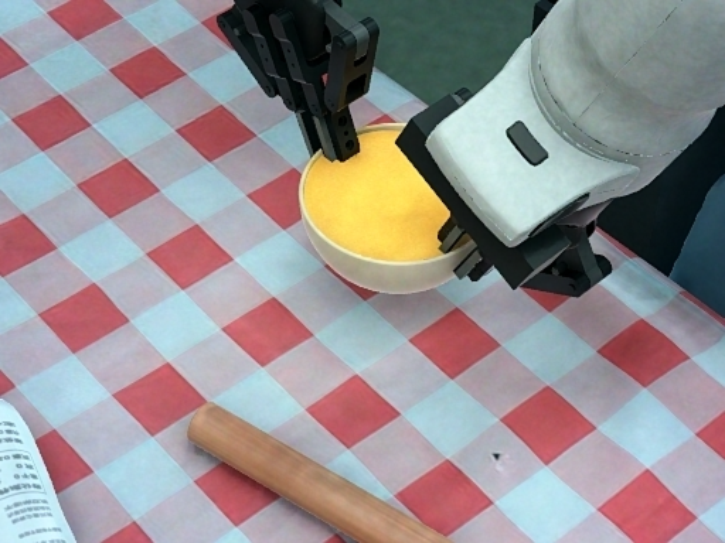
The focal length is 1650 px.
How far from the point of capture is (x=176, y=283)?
1.03 metres

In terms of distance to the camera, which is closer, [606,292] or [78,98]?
[606,292]

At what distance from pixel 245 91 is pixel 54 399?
0.947ft

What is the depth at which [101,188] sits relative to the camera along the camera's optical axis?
1083 mm

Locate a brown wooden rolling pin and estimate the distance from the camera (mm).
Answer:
(295, 465), 902 mm

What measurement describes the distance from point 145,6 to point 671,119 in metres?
0.59

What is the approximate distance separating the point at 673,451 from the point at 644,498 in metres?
0.04

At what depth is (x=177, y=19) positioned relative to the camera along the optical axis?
1199 millimetres

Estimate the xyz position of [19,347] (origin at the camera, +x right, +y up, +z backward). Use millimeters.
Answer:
(-206, -46, -991)

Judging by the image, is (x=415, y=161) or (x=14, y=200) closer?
(x=415, y=161)

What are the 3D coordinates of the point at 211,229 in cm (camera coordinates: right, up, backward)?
(-9.7, 2.7, -105.7)

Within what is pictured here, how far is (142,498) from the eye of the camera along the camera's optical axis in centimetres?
91.9

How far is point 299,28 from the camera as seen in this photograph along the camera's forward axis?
36.34 inches

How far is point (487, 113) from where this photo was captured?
735 millimetres

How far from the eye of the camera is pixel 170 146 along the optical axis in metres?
1.11

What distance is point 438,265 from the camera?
0.92 metres

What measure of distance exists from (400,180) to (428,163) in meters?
0.20

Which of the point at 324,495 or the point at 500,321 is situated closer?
the point at 324,495
